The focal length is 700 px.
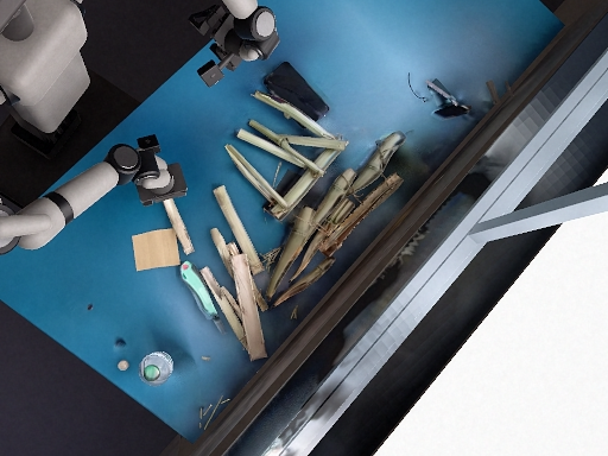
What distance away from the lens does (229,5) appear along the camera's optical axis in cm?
128.7

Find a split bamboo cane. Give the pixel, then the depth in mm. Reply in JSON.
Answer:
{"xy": [222, 301], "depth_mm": 1611}

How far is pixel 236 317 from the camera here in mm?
1621

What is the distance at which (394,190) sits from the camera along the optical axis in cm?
170.9

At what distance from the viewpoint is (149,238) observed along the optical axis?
1.625m

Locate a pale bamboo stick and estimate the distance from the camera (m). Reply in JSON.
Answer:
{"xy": [172, 208], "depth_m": 1.622}

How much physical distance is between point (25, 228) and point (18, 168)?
42.21 inches

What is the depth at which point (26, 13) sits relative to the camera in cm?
119.0

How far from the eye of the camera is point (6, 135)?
213.1 centimetres

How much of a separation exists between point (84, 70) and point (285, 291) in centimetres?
67.2

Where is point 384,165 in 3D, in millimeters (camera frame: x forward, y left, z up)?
(1704, -194, 151)

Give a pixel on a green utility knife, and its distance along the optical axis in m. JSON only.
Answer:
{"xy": [188, 278], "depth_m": 1.611}

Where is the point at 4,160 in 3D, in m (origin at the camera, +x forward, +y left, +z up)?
(2.119, 0.904, 0.202)

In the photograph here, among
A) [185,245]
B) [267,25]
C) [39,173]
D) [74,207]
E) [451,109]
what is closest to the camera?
[74,207]

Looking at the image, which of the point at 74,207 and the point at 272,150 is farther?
the point at 272,150

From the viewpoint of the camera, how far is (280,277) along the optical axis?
1.631 meters

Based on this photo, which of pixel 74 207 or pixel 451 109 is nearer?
pixel 74 207

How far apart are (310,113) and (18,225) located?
799 mm

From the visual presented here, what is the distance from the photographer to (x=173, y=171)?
151.0 cm

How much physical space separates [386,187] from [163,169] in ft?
1.791
